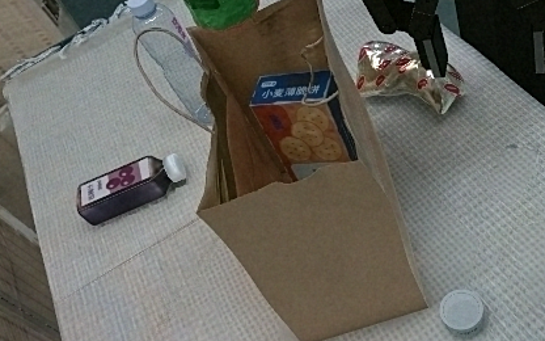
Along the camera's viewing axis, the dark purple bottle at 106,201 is 92 cm out.
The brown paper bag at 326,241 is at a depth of 56 cm.
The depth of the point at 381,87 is 85 cm.
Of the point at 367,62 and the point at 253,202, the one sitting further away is the point at 367,62.
